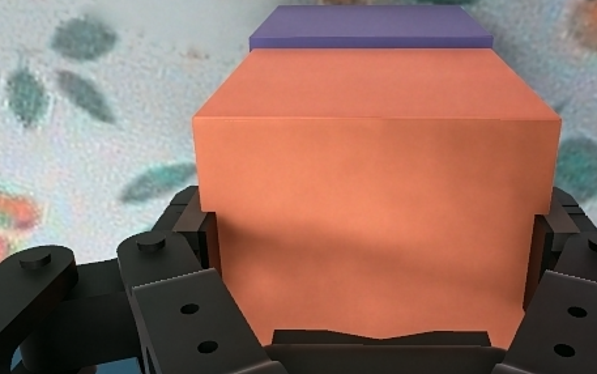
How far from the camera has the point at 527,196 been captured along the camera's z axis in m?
0.117

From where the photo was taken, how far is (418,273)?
4.96 inches

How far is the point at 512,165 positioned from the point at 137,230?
8.29 inches

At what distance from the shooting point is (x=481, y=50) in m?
0.171

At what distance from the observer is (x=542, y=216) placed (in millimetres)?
117

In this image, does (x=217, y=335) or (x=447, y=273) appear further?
(x=447, y=273)

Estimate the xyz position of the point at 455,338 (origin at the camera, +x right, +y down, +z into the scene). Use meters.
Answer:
(0.022, 0.022, 0.086)

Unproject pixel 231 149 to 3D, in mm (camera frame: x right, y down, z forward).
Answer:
(-13, -7, 119)

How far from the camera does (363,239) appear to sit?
12.4cm

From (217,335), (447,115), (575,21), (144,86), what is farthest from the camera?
(144,86)

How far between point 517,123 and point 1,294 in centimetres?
9.2

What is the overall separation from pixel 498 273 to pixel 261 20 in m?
0.157

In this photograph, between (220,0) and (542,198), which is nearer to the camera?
(542,198)

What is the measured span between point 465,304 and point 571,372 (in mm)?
60

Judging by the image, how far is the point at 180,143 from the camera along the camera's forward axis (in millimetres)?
269

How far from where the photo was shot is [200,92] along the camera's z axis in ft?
0.850

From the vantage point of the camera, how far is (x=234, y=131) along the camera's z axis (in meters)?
0.118
